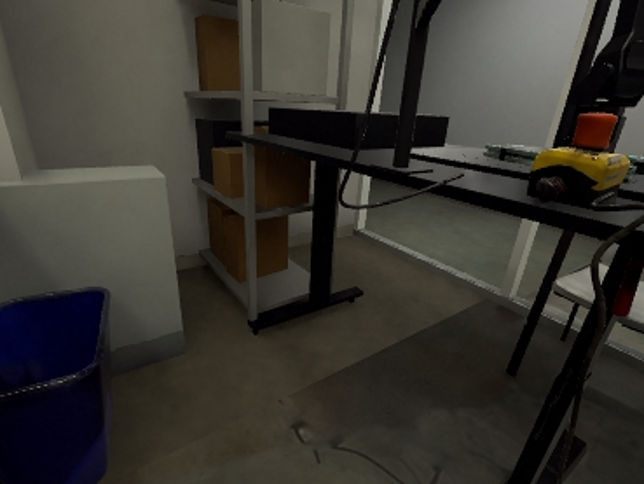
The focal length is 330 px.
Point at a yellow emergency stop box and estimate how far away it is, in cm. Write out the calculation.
Pixel: (555, 175)
Opposite edges: (574, 206), (582, 148)
Size in pixels = sqrt((582 - 574)^2 + (206 - 148)^2) = 59 px
Real size: about 6.9 cm
Depth = focal length * real size / size in pixels = 330 * 6.9 / 59 = 38.6 cm
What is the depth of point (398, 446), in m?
0.982
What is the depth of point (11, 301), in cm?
90.8
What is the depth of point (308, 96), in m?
1.221
